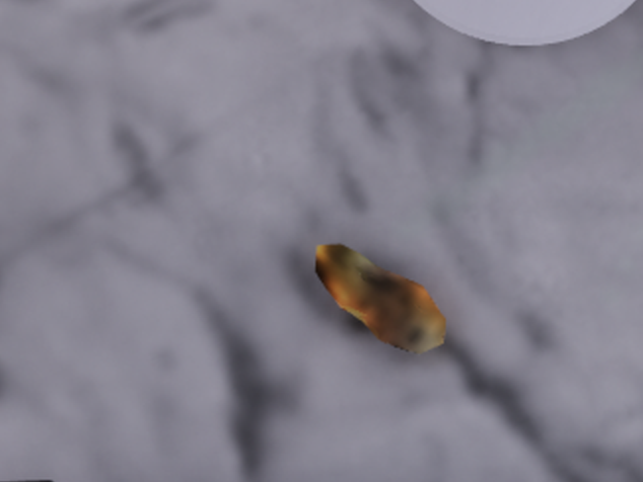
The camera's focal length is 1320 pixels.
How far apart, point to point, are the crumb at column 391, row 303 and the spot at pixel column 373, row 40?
41 mm

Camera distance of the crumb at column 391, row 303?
188 mm

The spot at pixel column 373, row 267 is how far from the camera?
190 mm

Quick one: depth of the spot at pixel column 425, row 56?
199 mm

